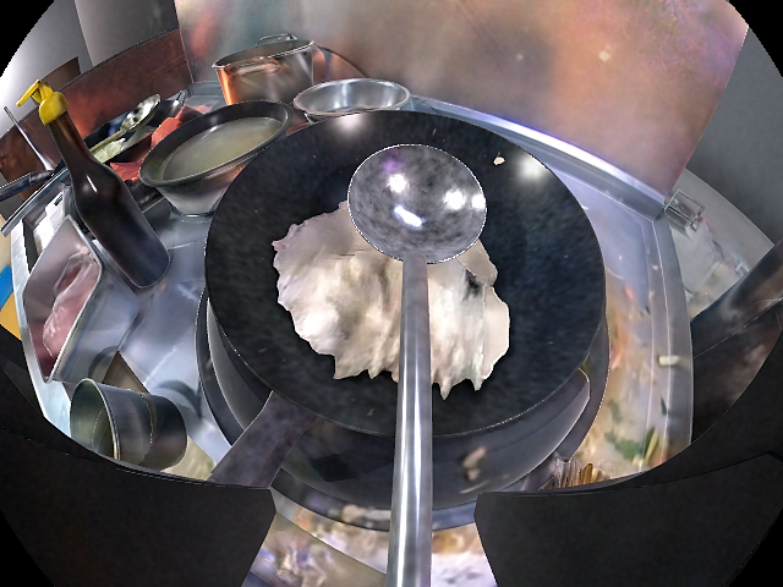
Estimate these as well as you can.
**Figure out if the end effector must move up or down in its own image frame to point at the long silver metal ladle at (385,203).
A) up
B) down**
A) up

**Does pointing the jaws straight at the spot at pixel (269,346) require an upward or a downward shift in the gripper camera image?
A) up
B) down**
A) up

**Quick one: in the hand's frame, is the dark sauce bottle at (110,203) up or down from the tool line, and how far?
A) down 14.9 cm
B) up 14.9 cm**
B) up 14.9 cm

**By how much should the gripper move forward to bring its tips level with the long silver metal ladle at (385,203)?
A) 22.9 cm
B) 10.4 cm**
A) 22.9 cm

**Teleop check: in the wrist view, should I jog up or down to line up with the spot at pixel (535,239), and how far?
A) up 9.9 cm
B) down 9.9 cm**
A) up 9.9 cm

**In this wrist-cam shot, is the spot at pixel (505,175) on the left or the right side of the fingers?
A) left
B) right**
B) right

**How far is the steel rectangular tray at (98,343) from the end effector fingertips?
A) 38.1 cm
B) 17.5 cm**
A) 38.1 cm

**Can you confirm the dark sauce bottle lies to the right of the end effector?
A) Yes
B) No**
B) No

